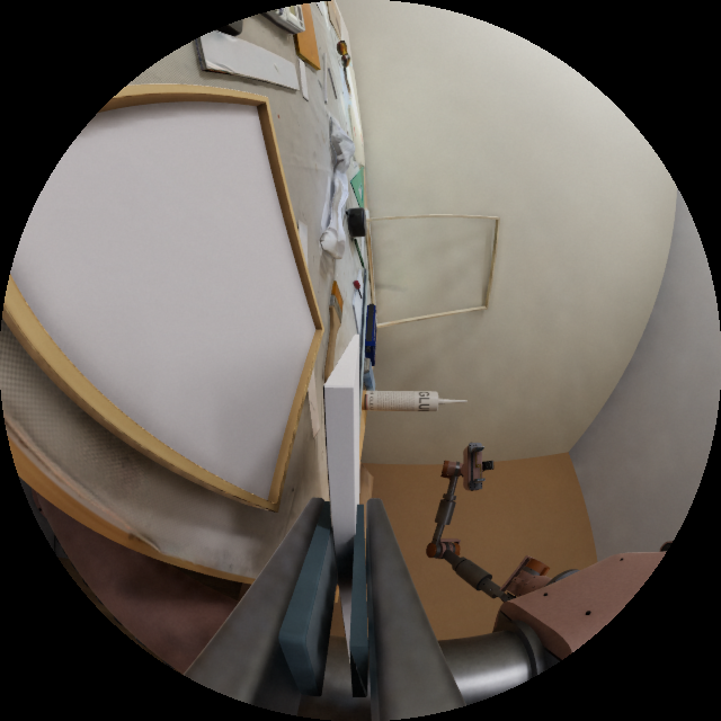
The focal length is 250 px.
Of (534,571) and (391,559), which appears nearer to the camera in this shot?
(391,559)

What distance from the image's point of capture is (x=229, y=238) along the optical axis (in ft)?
0.336

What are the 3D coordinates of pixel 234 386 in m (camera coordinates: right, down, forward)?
(-0.064, 0.014, 0.116)

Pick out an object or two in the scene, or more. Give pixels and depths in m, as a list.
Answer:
- white strip (294, 86): 0.150 m
- black tape measure (359, 228): 0.483 m
- white crumpled cloth (334, 249): 0.326 m

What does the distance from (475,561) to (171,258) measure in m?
2.054

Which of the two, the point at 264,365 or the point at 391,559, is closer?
the point at 391,559

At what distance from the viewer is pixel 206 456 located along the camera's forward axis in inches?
3.55

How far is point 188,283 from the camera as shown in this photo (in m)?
0.081

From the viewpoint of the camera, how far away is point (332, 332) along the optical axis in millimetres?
366

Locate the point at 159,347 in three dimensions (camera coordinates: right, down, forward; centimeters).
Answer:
(-7.1, -0.5, 6.8)

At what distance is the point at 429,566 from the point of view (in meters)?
1.262

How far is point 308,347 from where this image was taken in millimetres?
223

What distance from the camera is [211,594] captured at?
198 millimetres

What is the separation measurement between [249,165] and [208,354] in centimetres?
11.3

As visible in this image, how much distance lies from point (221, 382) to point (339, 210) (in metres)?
0.358

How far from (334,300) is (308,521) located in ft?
1.139

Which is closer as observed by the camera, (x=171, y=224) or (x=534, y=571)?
(x=171, y=224)

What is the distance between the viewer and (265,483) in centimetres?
13.8
